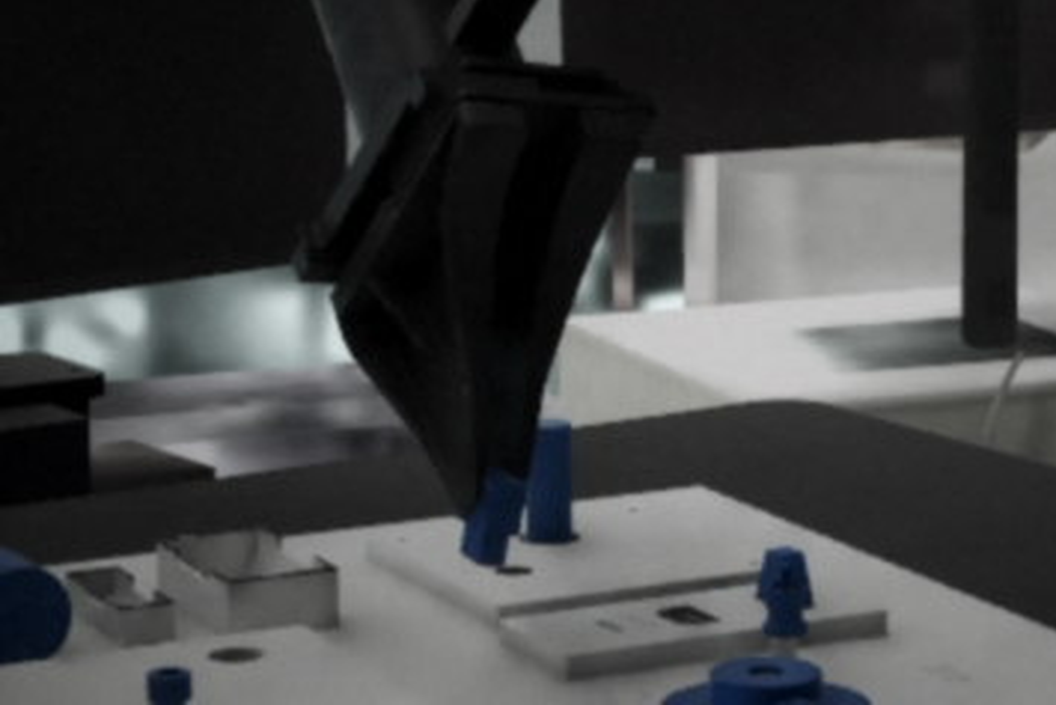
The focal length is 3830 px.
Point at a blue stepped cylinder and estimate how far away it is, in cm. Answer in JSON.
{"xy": [780, 611], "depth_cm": 119.0}
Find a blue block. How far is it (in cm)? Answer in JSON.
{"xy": [495, 525], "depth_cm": 114.3}
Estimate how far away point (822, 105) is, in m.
2.775
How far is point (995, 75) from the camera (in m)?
2.737
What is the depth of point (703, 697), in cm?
113.3
